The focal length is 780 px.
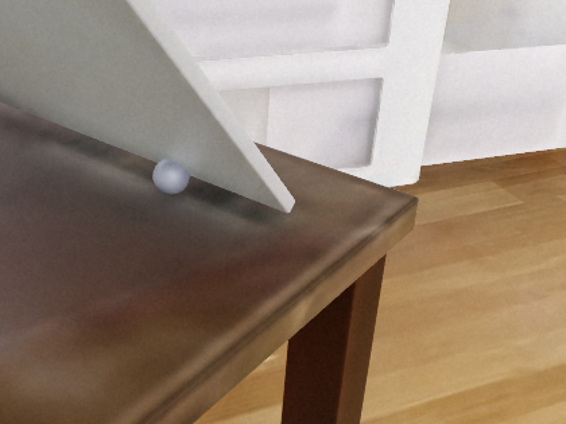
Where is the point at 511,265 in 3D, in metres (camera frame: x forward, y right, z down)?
(0.549, 0.158, 0.037)

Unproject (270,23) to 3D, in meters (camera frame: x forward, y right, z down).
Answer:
(0.445, -0.007, -0.107)

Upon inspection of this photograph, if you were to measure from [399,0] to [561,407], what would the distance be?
0.800ft

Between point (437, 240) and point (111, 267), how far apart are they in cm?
42.3

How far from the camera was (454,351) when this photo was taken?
46.2 centimetres

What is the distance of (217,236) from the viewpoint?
0.633 feet

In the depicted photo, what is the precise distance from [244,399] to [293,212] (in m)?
0.232

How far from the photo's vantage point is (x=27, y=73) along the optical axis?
0.198 metres

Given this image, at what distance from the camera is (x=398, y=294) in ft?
1.673

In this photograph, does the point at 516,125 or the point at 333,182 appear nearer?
the point at 333,182

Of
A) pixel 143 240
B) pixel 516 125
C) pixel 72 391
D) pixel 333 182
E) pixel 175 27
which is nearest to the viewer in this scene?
pixel 72 391

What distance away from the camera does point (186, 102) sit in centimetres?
15.7

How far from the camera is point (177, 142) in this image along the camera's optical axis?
187mm

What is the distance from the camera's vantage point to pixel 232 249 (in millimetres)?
188

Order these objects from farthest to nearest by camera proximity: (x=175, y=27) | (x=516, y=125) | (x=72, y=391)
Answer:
1. (x=516, y=125)
2. (x=175, y=27)
3. (x=72, y=391)

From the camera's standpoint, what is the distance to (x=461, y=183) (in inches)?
25.84

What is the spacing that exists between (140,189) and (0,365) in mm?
76

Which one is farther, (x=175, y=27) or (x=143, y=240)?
(x=175, y=27)

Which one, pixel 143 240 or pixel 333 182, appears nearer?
pixel 143 240

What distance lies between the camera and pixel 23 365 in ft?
0.482

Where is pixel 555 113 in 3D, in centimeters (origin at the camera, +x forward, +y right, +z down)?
(56.7, 19.3, -7.0)

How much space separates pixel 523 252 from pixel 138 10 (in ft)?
1.587

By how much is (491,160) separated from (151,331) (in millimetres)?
584
